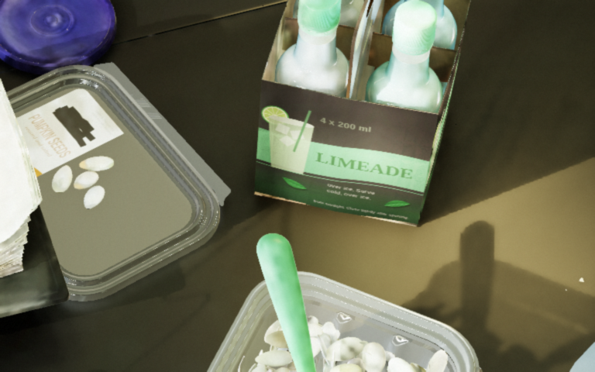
The vector from the plastic lid seen at x=126, y=239 to the green spoon seen at x=284, y=283 has a length of 0.143 m.
The vector from the seed seen at x=82, y=183 to the spot at x=156, y=5 has a length of 0.173 m.
The vector from the spot at x=473, y=259 to the spot at x=235, y=290 has a length of 0.156 m.
The vector from the spot at x=466, y=292 to the spot at x=506, y=133 has a length of 0.138 m.
The vector from the spot at x=439, y=292 to the spot at x=38, y=129 has a length of 0.291 m.
The camera is separated from the spot at x=439, y=292 by 1.153 m.
